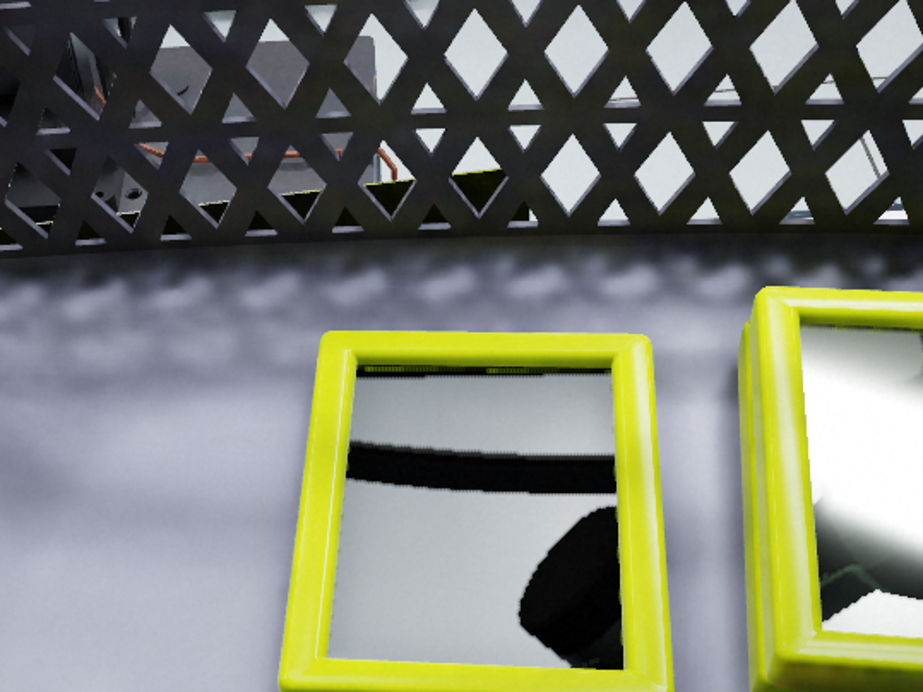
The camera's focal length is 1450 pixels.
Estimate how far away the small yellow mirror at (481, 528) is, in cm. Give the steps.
Physical span ~ 4.1 cm
Edges: (296, 524), (664, 533)
Span in the image = sqrt((664 - 296)**2 + (533 - 524)**2) = 368 px
Depth = focal length * physical span / span in the image = 1450 * 4.1 / 368 = 16.2 cm
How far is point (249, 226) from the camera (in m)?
0.207
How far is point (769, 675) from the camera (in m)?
0.147
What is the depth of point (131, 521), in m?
0.177
